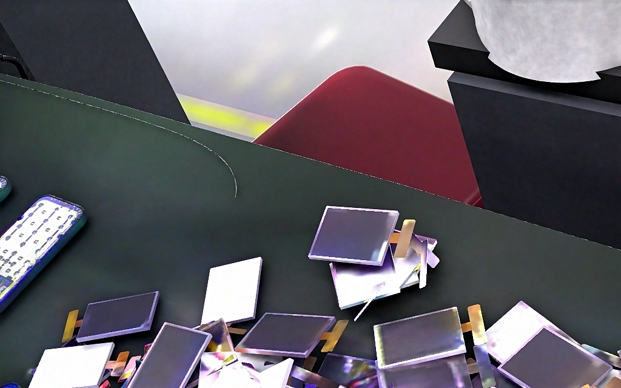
### Estimate the camera's range to the loose screen @ (140, 307). Roughly is fine.
69 cm.

### Could you tell me how far apart pixel (145, 308) and the phone circuit board @ (19, 240) really are? Roughly is fine.
13 cm.

### From where this photo was taken, how far away is the phone circuit board @ (19, 240)? Roughly is fine.
77 cm.

### distance camera pixel (427, 222)
Roughly is fine.
68 cm.

### Estimate the camera's range to pixel (96, 74). Roughly is fine.
121 cm.

